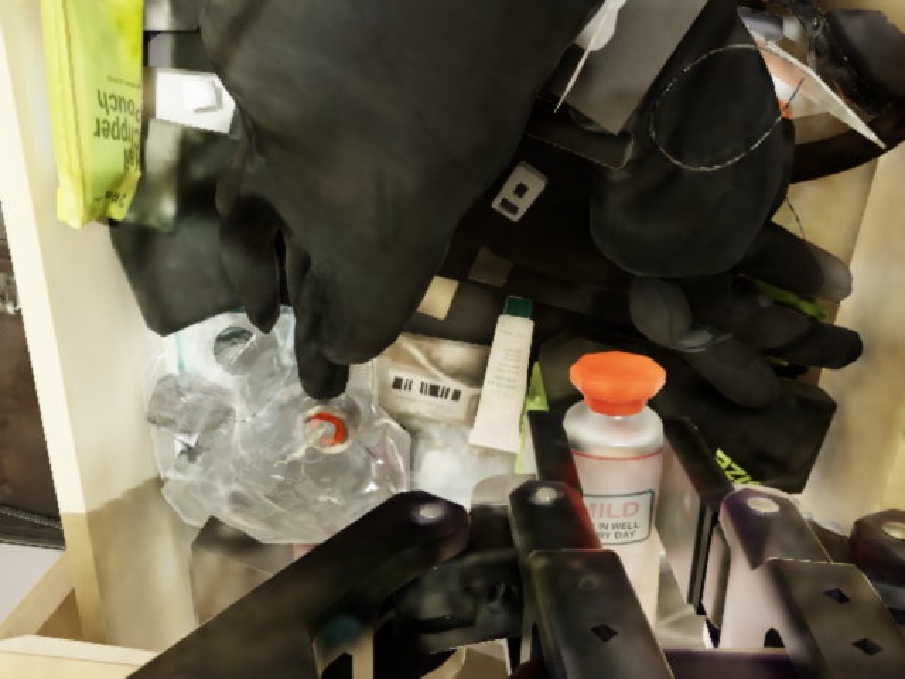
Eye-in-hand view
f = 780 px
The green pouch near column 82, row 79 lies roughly twenty-three centimetres from the fingertips.
